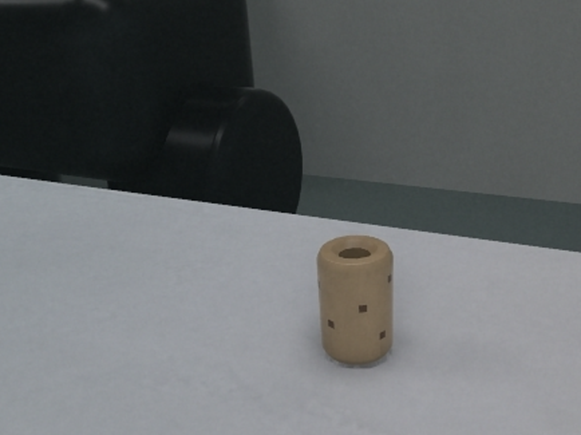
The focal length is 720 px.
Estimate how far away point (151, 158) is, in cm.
45.9
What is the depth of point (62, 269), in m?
0.22
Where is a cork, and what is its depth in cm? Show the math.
Position in the image: (362, 292)
Edge pixels: (354, 235), (354, 365)
Span in the image = 365 − 235 = 130 px
True span ≈ 2.9 cm
Depth = focal length × true span ÷ span in the image = 720 × 2.9 ÷ 130 = 16.1 cm
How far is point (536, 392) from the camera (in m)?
0.15
